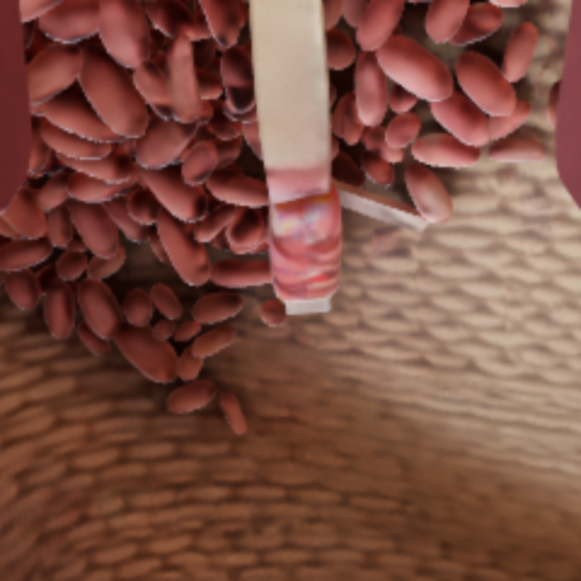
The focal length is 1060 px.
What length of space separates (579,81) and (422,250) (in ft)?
0.417

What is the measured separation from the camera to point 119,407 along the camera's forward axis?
0.327 metres

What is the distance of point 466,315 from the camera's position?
286 millimetres

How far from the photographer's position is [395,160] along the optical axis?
0.847ft

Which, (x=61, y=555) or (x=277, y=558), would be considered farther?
(x=277, y=558)

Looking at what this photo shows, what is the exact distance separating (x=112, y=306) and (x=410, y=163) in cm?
9.7

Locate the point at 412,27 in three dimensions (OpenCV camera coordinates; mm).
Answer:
(27, -58, 244)

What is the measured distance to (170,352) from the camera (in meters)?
0.315

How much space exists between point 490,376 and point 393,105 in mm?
86

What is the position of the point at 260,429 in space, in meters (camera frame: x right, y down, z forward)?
(-0.010, 0.044, 0.331)

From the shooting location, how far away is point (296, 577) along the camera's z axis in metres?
0.339

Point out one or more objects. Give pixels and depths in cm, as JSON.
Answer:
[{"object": "loose red kernel", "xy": [429, 192], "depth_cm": 25.9}]

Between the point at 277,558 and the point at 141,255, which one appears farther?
the point at 277,558

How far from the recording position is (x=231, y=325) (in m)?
0.311

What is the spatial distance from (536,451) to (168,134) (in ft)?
0.461

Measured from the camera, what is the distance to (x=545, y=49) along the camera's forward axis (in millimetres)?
240

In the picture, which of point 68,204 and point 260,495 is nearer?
point 68,204

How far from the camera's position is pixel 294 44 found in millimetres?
220
